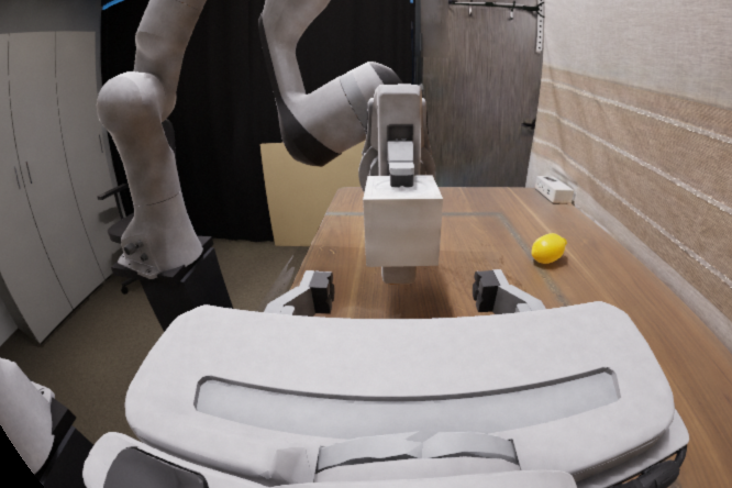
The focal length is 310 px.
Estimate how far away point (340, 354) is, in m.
0.097
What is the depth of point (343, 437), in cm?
6.9
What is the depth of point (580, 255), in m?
0.582
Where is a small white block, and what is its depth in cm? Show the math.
Location: (417, 215)
Opposite edges: (402, 186), (402, 265)
Apparent size = 265 − 186 = 79 px
Actual size ≈ 5.8 cm
Distance = focal length × actual size ÷ apparent size = 310 × 5.8 ÷ 79 = 22.8 cm
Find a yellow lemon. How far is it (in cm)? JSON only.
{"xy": [550, 243], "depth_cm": 54.1}
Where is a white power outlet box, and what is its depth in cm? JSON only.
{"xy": [559, 189], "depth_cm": 83.9}
